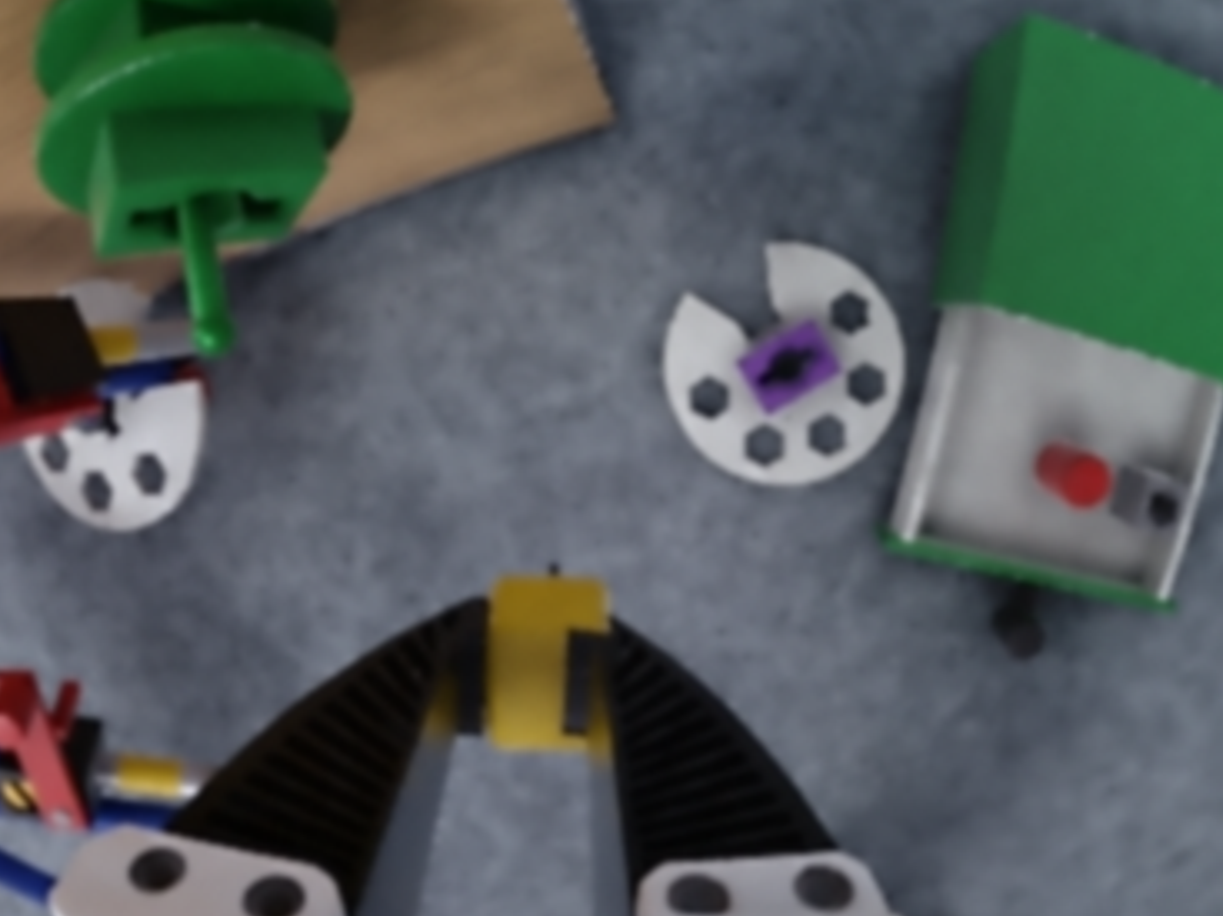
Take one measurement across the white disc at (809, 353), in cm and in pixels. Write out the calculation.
Actual size ~ 6.3 cm
Edges: (686, 430), (886, 306)
Size in the image = sqrt((886 - 686)**2 + (430 - 306)**2) = 235 px
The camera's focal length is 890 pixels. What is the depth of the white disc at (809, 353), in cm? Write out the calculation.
Distance from the camera = focal length * actual size / size in the image = 890 * 6.3 / 235 = 23.9 cm
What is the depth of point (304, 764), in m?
0.080
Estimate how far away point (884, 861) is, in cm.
25.8
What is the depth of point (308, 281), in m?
0.241
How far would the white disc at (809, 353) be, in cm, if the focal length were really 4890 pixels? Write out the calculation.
Distance from the camera = focal length * actual size / size in the image = 4890 * 6.3 / 235 = 131.1 cm
